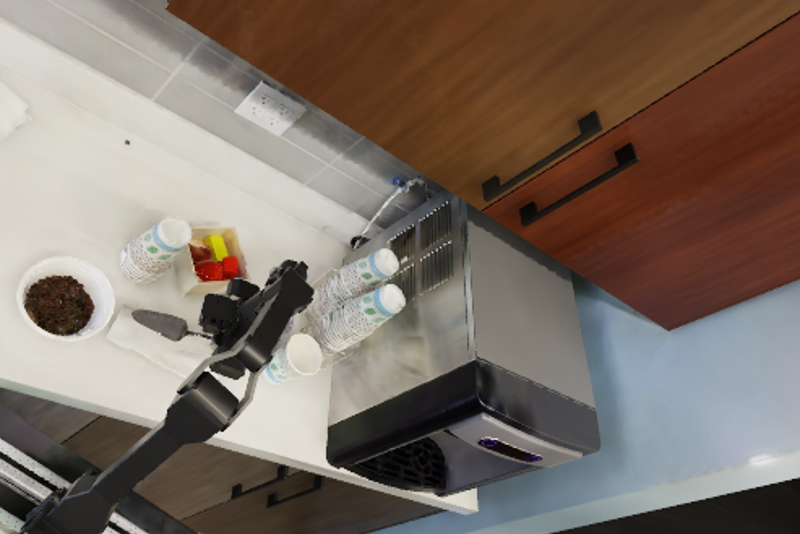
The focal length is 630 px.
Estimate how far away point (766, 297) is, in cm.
129.3
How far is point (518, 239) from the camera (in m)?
1.470
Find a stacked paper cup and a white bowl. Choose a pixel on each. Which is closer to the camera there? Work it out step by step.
Stacked paper cup: at (359, 318), depth: about 132.2 cm
White bowl: at (101, 297), depth: about 114.2 cm
Comparison: 114.2 < 132.2
Closer: white bowl
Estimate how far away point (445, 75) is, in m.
0.871
